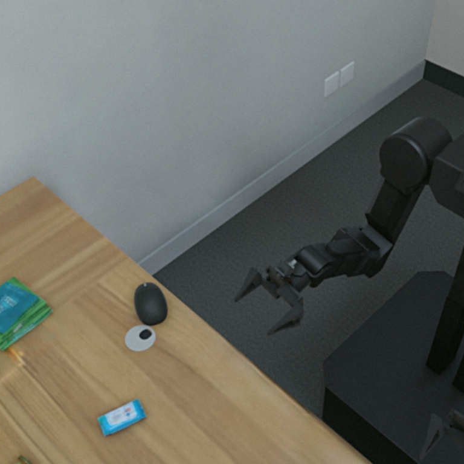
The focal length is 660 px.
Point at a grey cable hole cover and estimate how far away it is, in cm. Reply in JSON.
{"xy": [130, 342], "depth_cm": 149.1}
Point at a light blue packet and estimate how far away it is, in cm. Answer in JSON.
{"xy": [122, 418], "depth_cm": 134.9}
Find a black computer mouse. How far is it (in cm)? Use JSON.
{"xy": [149, 309], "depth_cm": 150.6}
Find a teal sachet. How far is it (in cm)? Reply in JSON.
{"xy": [4, 301], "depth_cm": 153.6}
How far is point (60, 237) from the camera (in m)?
1.713
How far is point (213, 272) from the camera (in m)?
2.579
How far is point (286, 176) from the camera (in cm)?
291.8
